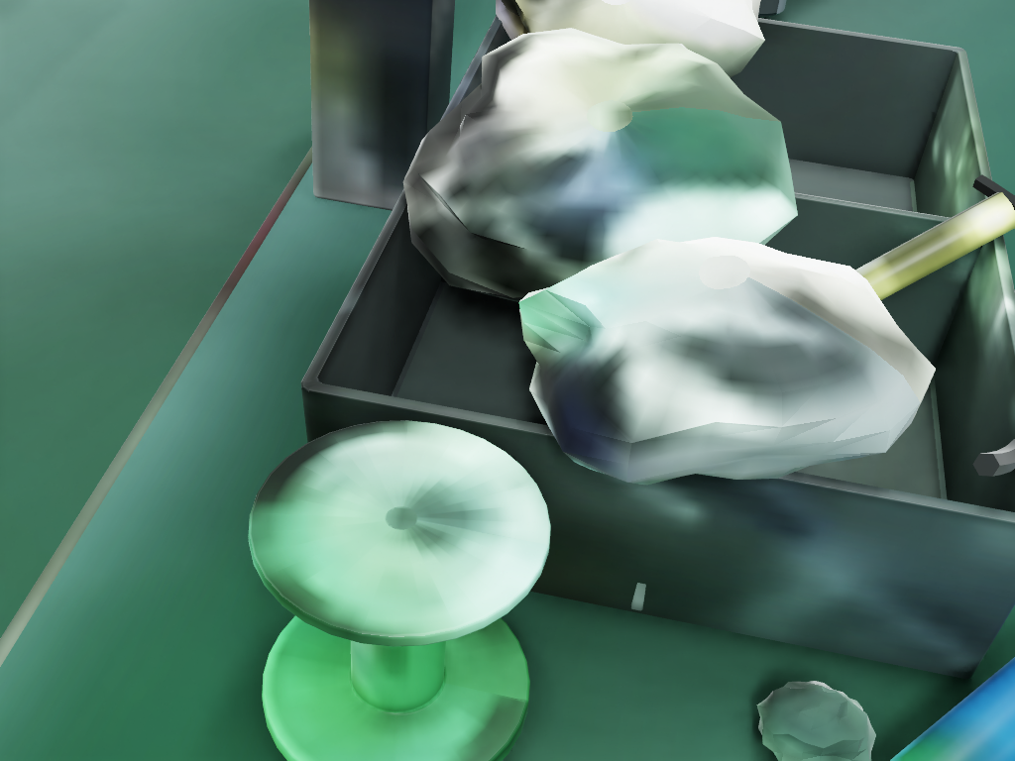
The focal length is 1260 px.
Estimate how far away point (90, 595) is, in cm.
35.9
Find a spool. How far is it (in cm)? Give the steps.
Pixel: (399, 591)
Endpoints: (269, 590), (530, 590)
Apparent size = 530 - 269 = 261 px
Real size ≈ 5.8 cm
Distance = focal length · real size / apparent size = 1260 · 5.8 / 261 = 28.0 cm
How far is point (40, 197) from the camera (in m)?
0.52
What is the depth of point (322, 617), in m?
0.27
